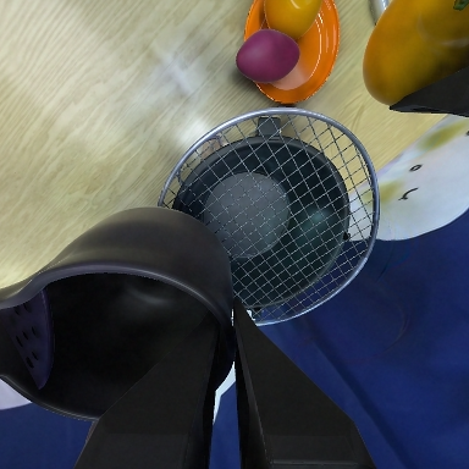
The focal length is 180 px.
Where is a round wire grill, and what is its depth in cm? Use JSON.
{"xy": [253, 114], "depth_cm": 15.9}
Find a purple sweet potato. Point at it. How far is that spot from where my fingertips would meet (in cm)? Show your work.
Where the fingertips would meet: at (227, 308), depth ≈ 11.1 cm
Purple sweet potato: at (260, 62), depth ≈ 23.8 cm
Forward = object depth − fingertip depth = 23.8 − 11.1 = 12.7 cm
Right of the fingertips ≈ 4.3 cm
Down from the fingertips ≈ -26.8 cm
Straight-line distance = √(forward² + right² + down²) = √(12.7² + 4.3² + (-26.8)²) = 30.0 cm
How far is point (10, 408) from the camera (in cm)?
29.2
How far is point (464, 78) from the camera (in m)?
0.089
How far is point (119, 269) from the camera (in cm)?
6.1
